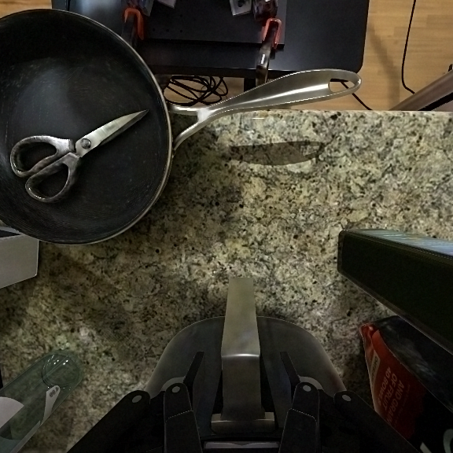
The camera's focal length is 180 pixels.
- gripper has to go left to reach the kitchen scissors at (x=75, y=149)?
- yep
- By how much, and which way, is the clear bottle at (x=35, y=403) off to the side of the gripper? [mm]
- Approximately 274 mm to the left.
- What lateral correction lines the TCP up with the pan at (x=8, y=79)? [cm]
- 31.3 cm to the left or so.
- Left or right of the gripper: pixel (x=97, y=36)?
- Going by the photo, left.
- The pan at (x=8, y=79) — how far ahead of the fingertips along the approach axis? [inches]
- 2.3 in.
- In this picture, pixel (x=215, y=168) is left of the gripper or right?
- left
